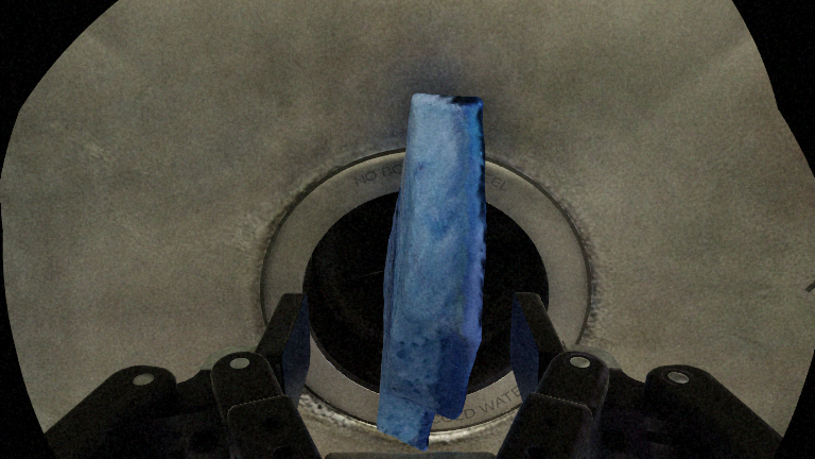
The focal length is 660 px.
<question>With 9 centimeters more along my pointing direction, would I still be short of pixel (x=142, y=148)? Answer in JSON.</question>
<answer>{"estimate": false}</answer>
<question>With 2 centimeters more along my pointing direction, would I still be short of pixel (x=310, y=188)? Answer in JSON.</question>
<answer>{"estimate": true}</answer>
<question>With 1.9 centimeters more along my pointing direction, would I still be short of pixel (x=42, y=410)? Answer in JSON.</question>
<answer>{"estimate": true}</answer>
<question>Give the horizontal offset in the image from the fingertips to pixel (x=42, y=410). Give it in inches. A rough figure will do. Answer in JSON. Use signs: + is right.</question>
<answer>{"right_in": -5}</answer>
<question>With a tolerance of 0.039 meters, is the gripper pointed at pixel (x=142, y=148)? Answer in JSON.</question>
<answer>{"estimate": false}</answer>
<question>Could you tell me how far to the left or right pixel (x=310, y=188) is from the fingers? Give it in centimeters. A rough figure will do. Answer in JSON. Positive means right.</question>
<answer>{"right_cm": -3}</answer>
